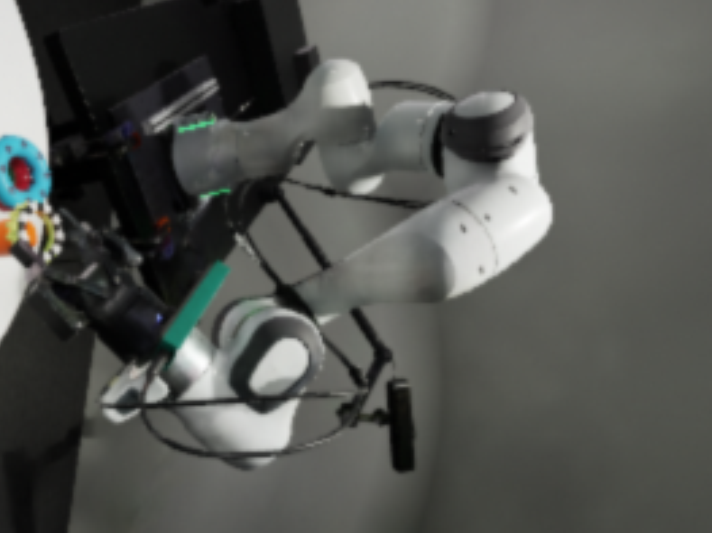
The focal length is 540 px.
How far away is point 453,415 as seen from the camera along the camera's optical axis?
73.74 inches

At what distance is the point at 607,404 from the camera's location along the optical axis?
5.914 ft

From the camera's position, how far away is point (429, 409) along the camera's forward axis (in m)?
1.893

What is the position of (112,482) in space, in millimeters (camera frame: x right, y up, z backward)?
(-1039, -908, -2045)

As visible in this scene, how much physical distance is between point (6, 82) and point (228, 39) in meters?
0.846

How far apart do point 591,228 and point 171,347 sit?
5.763 ft

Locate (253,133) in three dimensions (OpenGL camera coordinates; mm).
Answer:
(-214, 252, -1017)

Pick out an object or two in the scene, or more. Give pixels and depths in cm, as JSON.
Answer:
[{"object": "black panel", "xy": [258, 17], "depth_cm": 146.7}]

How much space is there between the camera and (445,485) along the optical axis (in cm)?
181.1

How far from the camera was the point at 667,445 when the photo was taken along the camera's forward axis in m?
1.744

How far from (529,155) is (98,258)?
1.751 ft

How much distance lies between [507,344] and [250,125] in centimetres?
121.0

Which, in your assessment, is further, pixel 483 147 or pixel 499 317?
pixel 499 317

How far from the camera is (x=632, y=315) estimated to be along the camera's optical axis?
6.126 ft

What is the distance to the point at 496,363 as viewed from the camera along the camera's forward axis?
1.897m

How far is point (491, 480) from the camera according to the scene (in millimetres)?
1793
